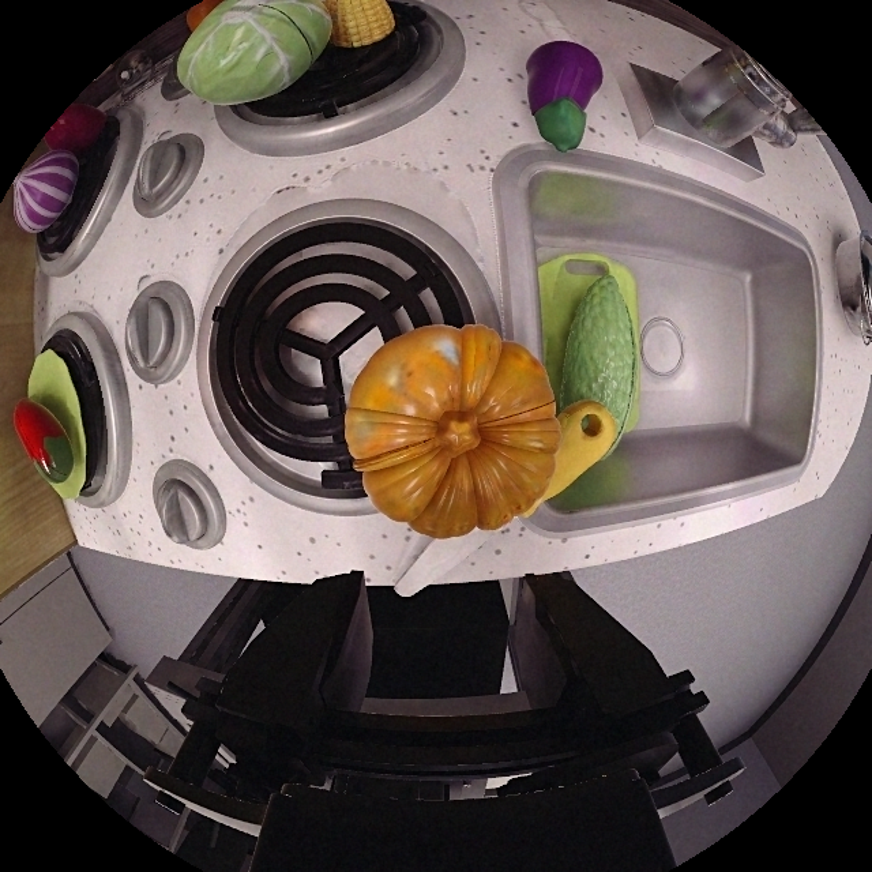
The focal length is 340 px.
How far does the stove knob seen at (142, 330) sit from the gripper fingertips? In centimeters, please. Use a full sentence.
=> From the end effector fingertips to the stove knob seen at (142, 330) it is 18cm.
wrist cam: the purple eggplant above or below the jaws' center line, how far
In centimeters, please. Use a full sentence.
=> In the tool frame, the up-or-down offset from the tool line to the purple eggplant is 20cm up.
how far r the fingers from the surface at (376, 448)
In centimeters, please. Tell me briefly.
=> Straight-line range from the fingertips to the surface at (376, 448): 5cm.
Which way should the end effector shift to line up with the purple eggplant, left or right? Use a full sentence.
=> In this image, the purple eggplant sits on the gripper's right.
Where does the surface at (739, 312) sit laterally compared with the fingertips? In centimeters, please. Use a full sentence.
=> Laterally, the surface at (739, 312) lies away from the gripper tips by 24cm to the right.
Are my fingertips within 40cm of the surface at (732, 481)?
=> yes
How far away from the viewer does the purple eggplant sit? In centimeters, please. Use a full sentence.
=> In camera coordinates, the purple eggplant has a depth of 9cm.
